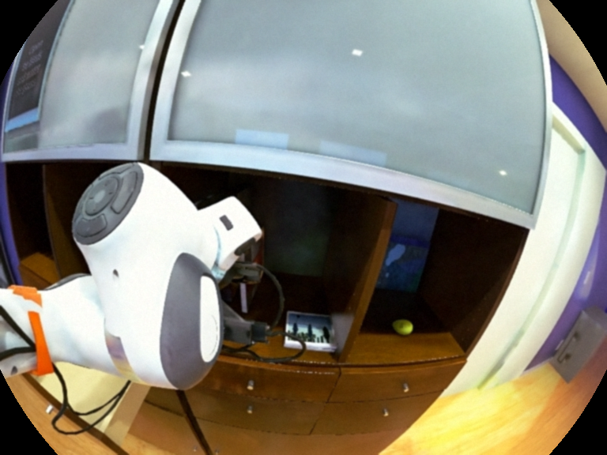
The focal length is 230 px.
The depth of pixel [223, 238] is 25 centimetres.
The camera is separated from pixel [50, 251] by 47 centimetres.
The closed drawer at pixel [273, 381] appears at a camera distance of 40 centimetres.
